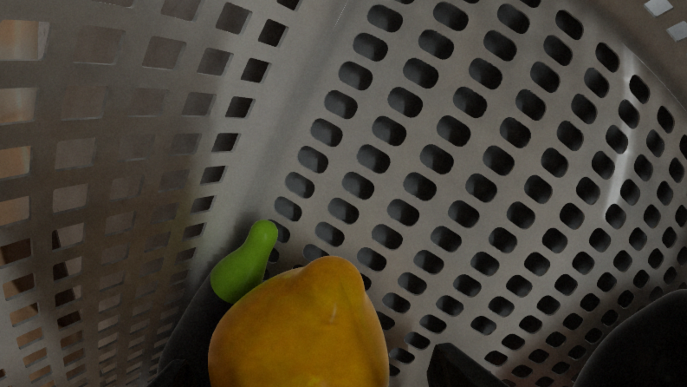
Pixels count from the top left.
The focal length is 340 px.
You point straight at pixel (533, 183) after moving 69 mm right and 55 mm up.
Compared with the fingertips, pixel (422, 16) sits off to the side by 29 mm right.
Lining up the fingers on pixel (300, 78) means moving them 4 mm left and 80 mm up.
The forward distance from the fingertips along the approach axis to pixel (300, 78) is 36 mm.
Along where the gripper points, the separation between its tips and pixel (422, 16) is 28 mm.
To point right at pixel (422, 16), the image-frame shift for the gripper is up.
